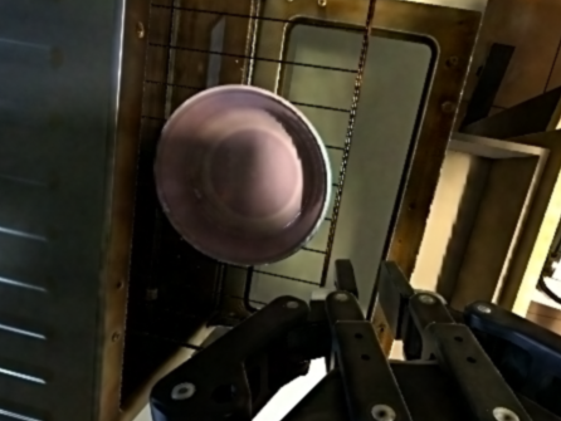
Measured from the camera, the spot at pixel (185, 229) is 24.1 cm away.
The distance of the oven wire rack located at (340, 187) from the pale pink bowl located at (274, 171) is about 5.0 cm.
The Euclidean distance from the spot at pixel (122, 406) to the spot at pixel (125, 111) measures 18.8 cm.
